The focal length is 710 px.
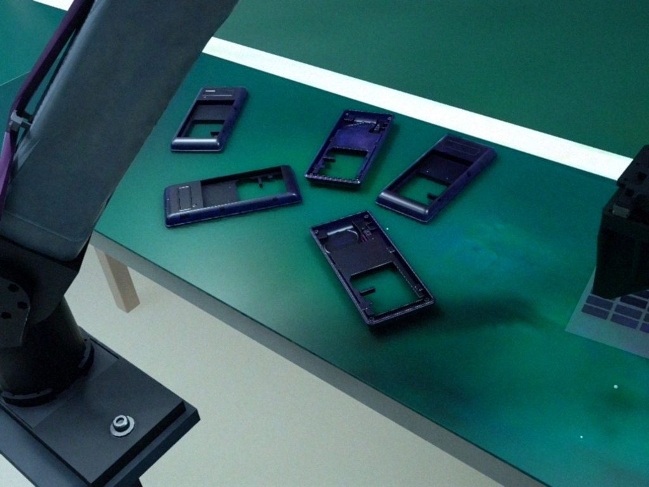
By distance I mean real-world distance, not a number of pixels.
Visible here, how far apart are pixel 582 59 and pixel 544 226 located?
317 mm

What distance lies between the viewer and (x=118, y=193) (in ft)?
2.239

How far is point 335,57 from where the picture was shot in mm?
873

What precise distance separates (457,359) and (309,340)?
0.106 meters

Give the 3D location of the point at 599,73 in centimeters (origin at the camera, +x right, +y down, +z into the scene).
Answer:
(30.4, -18.7, 78.4)

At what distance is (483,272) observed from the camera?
555mm

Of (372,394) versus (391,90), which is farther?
(391,90)

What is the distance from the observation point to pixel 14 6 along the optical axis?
1.100m

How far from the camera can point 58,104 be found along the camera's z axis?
13.45 inches

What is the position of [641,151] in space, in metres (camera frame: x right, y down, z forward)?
(0.201, -0.058, 0.450)

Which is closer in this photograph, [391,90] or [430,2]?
[391,90]

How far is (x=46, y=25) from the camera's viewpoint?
1028 mm

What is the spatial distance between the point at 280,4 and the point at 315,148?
1.295 feet

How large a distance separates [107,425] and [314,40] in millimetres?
613

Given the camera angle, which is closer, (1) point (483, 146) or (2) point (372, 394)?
(2) point (372, 394)

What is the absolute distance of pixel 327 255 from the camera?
0.568 m

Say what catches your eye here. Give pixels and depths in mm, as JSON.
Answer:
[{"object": "white strip", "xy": [483, 123], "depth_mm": 720}, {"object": "black plastic housing", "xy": [370, 250], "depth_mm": 574}]

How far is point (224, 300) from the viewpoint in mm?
557
